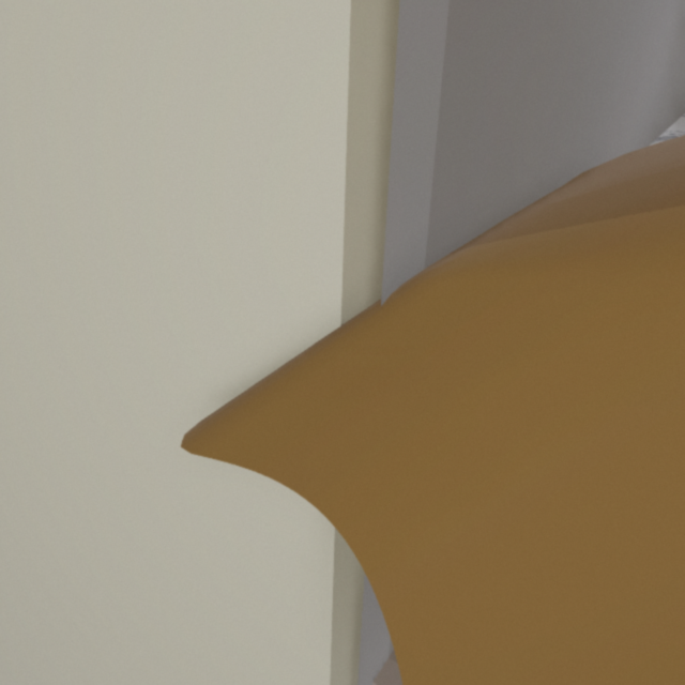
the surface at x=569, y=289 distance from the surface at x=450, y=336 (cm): 2
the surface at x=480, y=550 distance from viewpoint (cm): 8
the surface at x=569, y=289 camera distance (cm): 11
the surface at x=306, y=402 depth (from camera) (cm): 12
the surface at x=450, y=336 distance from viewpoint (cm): 11
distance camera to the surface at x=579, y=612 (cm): 7
